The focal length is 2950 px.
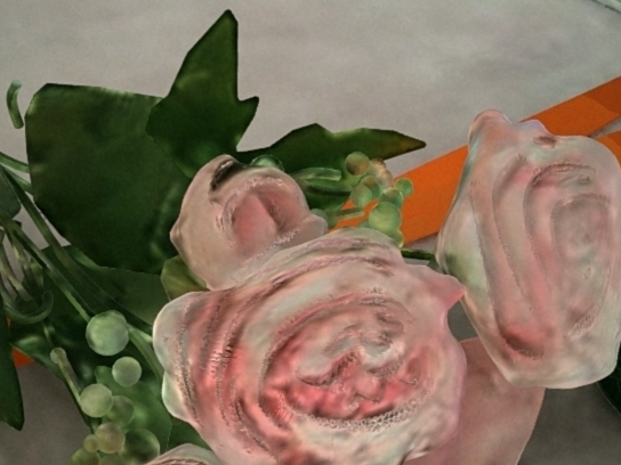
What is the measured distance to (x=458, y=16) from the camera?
887 millimetres

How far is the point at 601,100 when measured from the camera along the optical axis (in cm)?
85.2

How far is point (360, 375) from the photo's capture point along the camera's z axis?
60.8 centimetres

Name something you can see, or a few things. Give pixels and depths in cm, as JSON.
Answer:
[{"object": "pink flower bouquet", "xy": [353, 397], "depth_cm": 61.1}]

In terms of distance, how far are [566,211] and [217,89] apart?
0.337 ft

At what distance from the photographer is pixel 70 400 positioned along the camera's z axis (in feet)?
2.379

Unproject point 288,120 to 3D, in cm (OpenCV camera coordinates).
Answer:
(-0.6, -3.2, 83.3)

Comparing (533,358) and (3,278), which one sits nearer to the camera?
(533,358)

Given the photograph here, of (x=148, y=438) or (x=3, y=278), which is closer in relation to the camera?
(x=148, y=438)

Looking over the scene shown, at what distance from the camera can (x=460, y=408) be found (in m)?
0.631

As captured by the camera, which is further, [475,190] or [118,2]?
[118,2]

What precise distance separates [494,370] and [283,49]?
200 millimetres

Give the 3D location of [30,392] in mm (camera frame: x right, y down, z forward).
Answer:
(-69, 39, 726)

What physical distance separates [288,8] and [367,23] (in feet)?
0.079

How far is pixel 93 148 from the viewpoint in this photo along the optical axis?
0.693 metres

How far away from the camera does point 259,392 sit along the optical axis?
60.3 centimetres

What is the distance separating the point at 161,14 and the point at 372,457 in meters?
0.282

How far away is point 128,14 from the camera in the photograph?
870 millimetres
